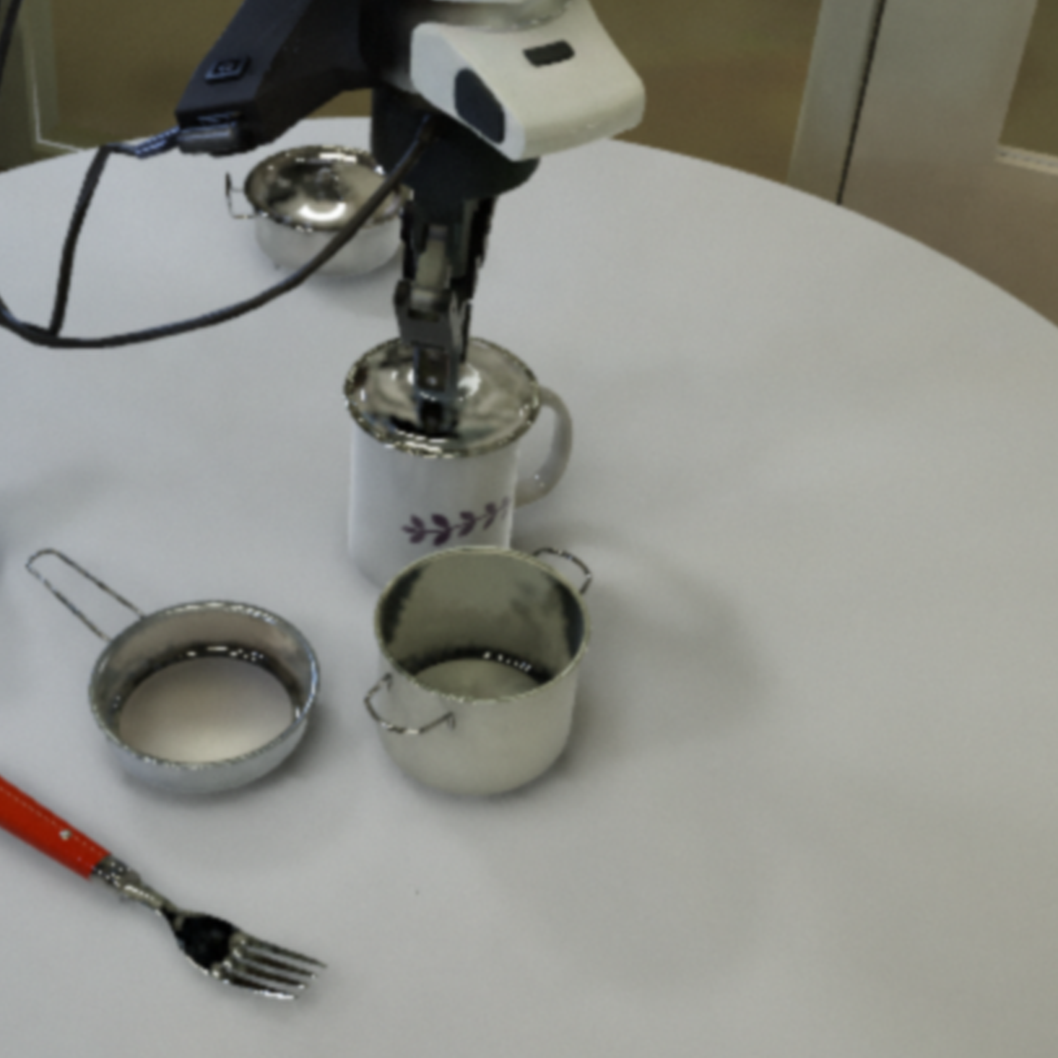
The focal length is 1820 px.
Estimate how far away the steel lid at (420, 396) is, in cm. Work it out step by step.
True size: about 9.5 cm
Edges: (343, 396), (540, 396)
Size in pixels = 540 - 343 = 197 px
Depth = focal length * true size / size in pixels = 1820 * 9.5 / 197 = 87.8 cm
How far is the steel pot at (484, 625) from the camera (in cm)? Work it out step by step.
True size: about 11.3 cm
Edges: (462, 794), (491, 546)
Size in pixels = sqrt((491 - 462)^2 + (794 - 546)^2) = 250 px
Depth = focal length * true size / size in pixels = 1820 * 11.3 / 250 = 82.3 cm
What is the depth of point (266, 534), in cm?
93.0
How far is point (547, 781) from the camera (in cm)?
83.1
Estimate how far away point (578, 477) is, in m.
1.00
